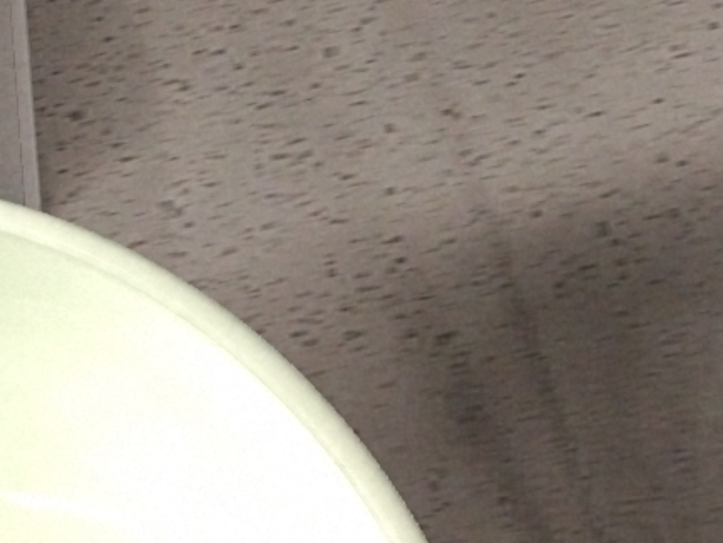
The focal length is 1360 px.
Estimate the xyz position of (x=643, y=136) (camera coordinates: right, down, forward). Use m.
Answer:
(0.071, -0.034, 0.338)

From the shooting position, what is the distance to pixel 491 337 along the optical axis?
12.89 inches

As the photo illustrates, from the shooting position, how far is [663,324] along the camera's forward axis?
0.319 m

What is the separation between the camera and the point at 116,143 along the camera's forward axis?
0.372 m

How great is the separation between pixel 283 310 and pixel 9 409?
0.596 feet

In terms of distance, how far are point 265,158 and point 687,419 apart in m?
0.129

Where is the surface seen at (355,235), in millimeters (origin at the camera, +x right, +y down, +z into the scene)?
(-1, -9, 346)

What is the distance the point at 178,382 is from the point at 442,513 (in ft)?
0.585

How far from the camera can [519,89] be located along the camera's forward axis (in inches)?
13.80

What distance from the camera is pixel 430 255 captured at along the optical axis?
33.9 centimetres

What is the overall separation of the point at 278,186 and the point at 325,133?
19 mm

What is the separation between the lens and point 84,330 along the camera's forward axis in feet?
0.478

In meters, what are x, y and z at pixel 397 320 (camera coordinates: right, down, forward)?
(0.009, 0.012, 0.335)

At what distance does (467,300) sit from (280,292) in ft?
0.157

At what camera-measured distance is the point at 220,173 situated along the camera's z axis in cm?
36.1

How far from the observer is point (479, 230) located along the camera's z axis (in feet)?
1.111

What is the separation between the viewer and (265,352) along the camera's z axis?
0.388 feet
